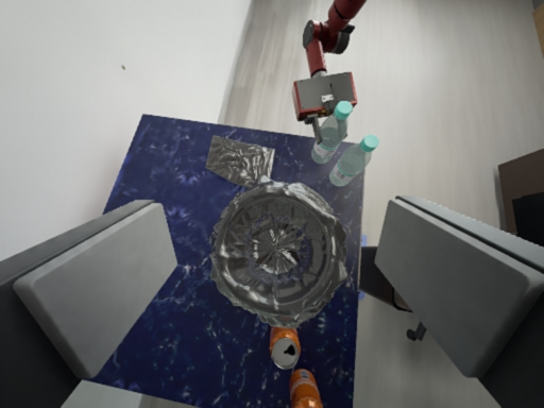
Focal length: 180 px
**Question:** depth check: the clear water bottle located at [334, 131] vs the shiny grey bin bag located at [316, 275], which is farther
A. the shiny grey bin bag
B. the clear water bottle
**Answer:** B.

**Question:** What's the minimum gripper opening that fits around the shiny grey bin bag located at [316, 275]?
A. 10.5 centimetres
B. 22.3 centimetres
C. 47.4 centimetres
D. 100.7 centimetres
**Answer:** B.

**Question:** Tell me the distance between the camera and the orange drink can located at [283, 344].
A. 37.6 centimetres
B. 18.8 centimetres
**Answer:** A.

